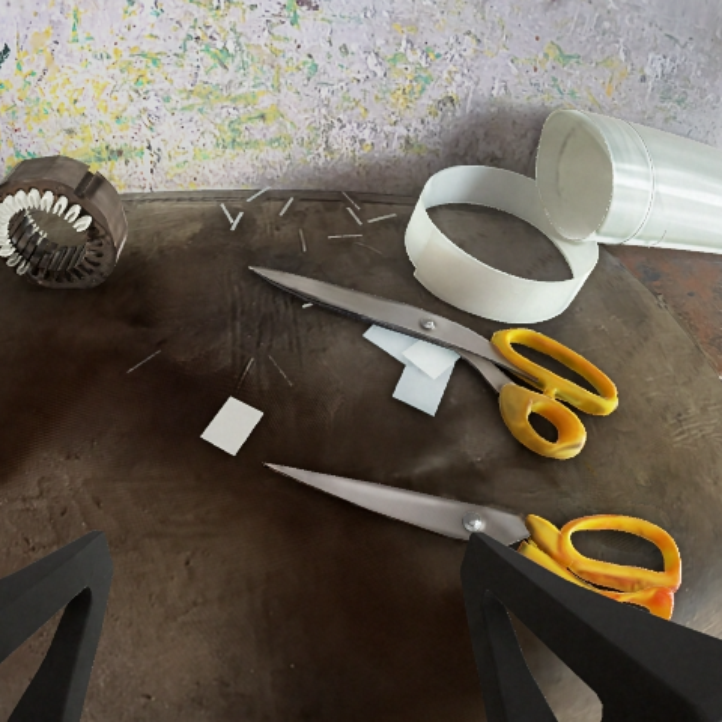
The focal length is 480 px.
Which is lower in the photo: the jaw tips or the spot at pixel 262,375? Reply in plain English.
In the photo, the jaw tips appear lower than the spot at pixel 262,375.
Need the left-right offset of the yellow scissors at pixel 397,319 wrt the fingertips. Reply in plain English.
2.6 inches right to line up with the yellow scissors at pixel 397,319.
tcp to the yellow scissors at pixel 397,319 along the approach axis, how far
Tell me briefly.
I'd say 8.0 inches.
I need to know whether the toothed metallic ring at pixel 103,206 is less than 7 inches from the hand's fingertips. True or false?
False
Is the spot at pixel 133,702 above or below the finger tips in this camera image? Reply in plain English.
In the camera image, the spot at pixel 133,702 is below the finger tips.
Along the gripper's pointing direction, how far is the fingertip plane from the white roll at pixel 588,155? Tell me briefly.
12.7 inches.
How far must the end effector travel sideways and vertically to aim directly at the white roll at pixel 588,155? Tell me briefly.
Roughly 10.9 inches right and 5.4 inches up.
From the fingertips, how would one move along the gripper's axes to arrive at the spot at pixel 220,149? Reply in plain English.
2.4 inches left, 4.7 inches up and 12.9 inches forward, relative to the hand.
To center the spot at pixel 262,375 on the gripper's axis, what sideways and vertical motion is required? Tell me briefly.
Move 0.7 inches left and 0.9 inches down.
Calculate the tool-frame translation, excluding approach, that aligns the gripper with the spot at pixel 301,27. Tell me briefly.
Roughly 0.3 inches right and 8.2 inches up.
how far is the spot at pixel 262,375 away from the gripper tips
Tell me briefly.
It measures 7.0 inches.
